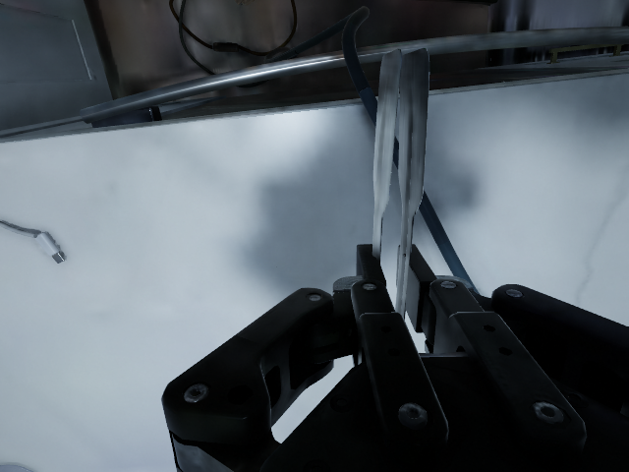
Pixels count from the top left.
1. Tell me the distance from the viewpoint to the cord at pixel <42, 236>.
10.3 in.
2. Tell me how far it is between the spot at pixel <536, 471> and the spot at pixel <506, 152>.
8.6 in.
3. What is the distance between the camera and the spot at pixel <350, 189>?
10.1 in.
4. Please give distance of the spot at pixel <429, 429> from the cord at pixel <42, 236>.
11.2 in.
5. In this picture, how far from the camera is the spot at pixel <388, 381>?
3.1 in.
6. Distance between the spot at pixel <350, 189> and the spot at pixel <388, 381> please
7.3 in.
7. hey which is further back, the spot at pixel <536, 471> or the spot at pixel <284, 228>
The spot at pixel <284, 228>.
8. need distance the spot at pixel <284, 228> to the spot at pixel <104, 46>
42.4 in.
